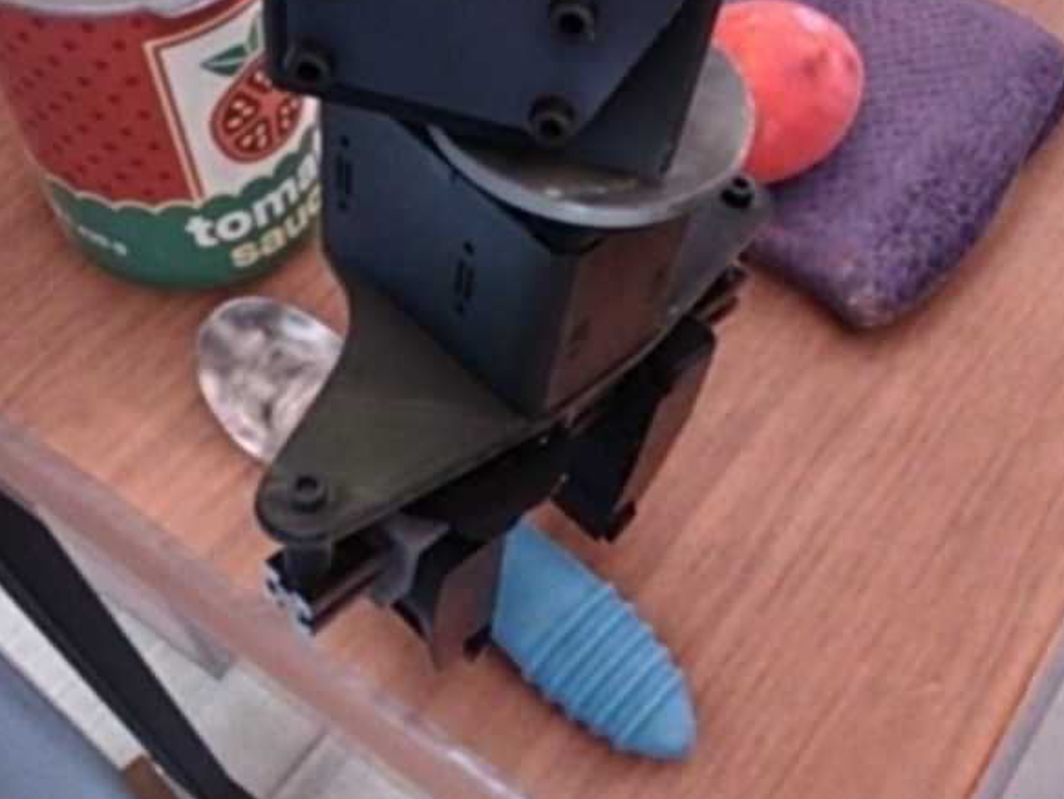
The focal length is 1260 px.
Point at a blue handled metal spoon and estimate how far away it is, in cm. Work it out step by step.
Position in the image: (574, 635)
Edges: (546, 699), (632, 605)
Size in the image = sqrt((632 - 546)^2 + (699 - 605)^2) = 127 px
Actual size: about 2.4 cm
Depth = focal length * actual size / size in the image = 1260 * 2.4 / 127 = 23.8 cm
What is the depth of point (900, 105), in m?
0.302
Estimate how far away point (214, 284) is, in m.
0.284
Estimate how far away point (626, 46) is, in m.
0.118
